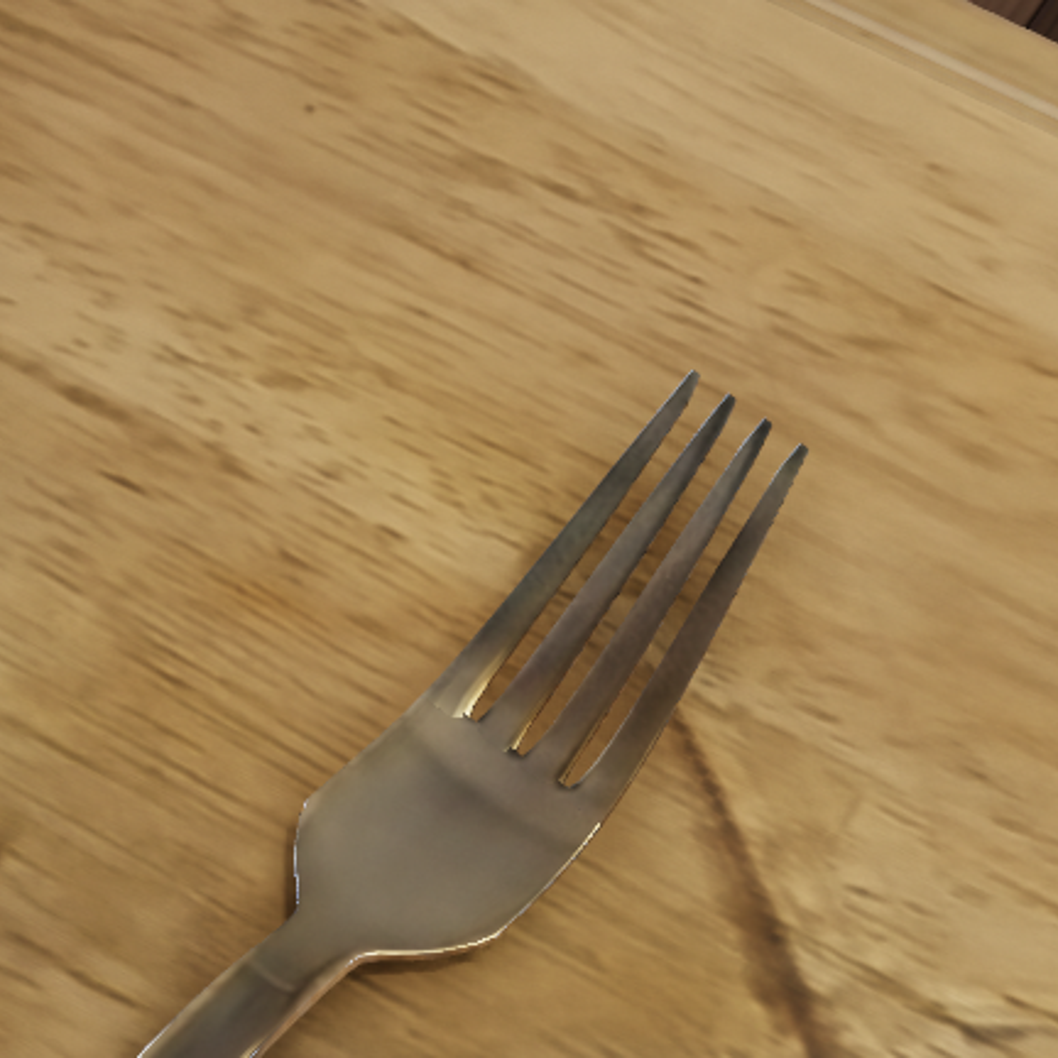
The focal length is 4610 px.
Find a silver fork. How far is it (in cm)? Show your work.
Pixel: (388, 863)
Endpoints: (416, 702), (582, 851)
Size in pixels = √((582 − 416)² + (851 − 702)²) = 223 px
True size ≈ 2.6 cm
Distance = focal length × true size ÷ size in pixels = 4610 × 2.6 ÷ 223 = 53.7 cm
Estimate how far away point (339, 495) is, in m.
0.539
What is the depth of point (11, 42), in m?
0.574
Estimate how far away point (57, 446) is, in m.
0.543
